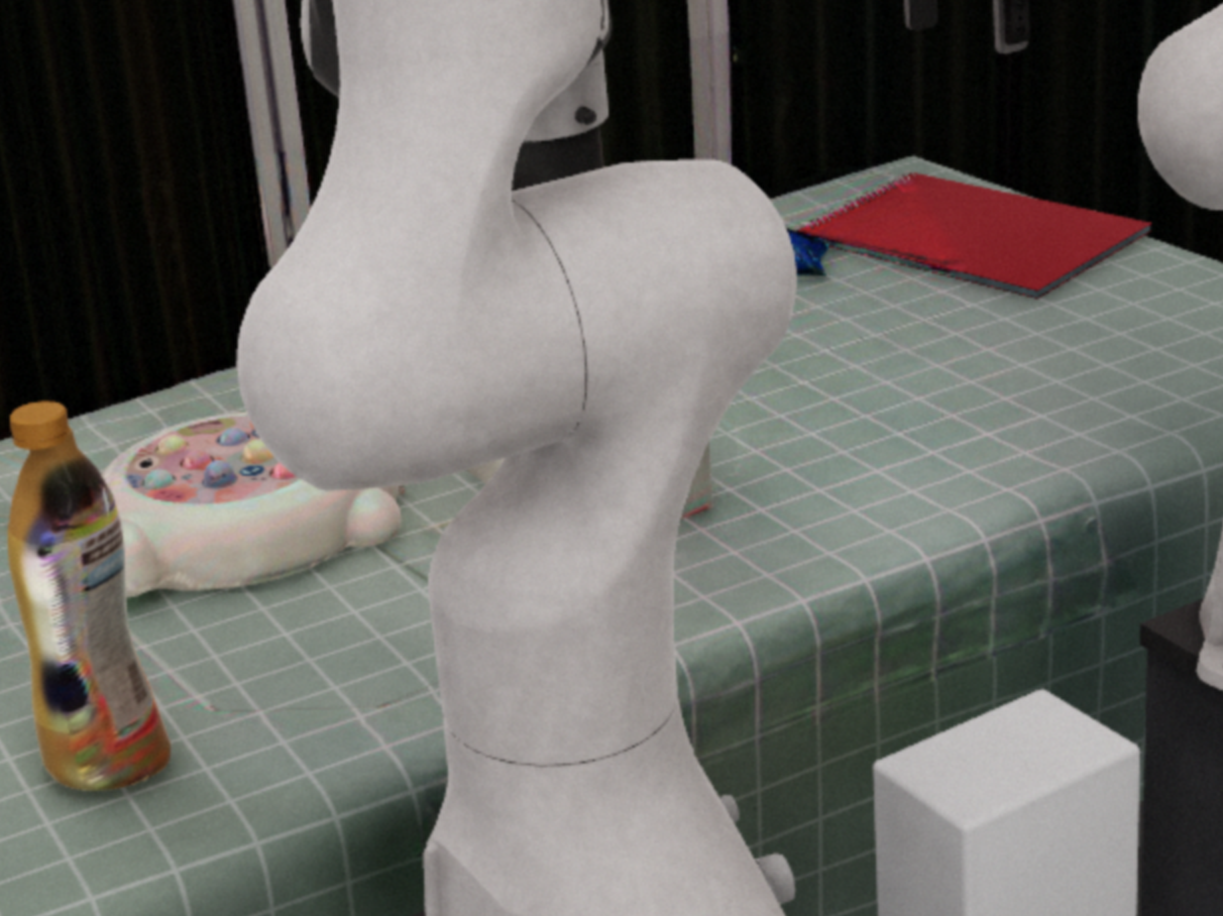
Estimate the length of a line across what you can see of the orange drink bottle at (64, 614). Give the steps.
Actual span ≈ 5.8 cm
Endpoints: (22, 624), (126, 601)
Apparent span = √((126 − 22)² + (624 − 601)²) = 107 px
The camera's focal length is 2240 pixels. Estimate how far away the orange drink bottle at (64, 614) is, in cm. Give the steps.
Depth = focal length × actual span ÷ apparent span = 2240 × 5.8 ÷ 107 = 121.4 cm
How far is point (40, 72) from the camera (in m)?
1.878
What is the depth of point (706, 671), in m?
1.354
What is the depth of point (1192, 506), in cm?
153.1
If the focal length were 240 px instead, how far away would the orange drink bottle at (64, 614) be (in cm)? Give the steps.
Depth = focal length × actual span ÷ apparent span = 240 × 5.8 ÷ 107 = 13.0 cm
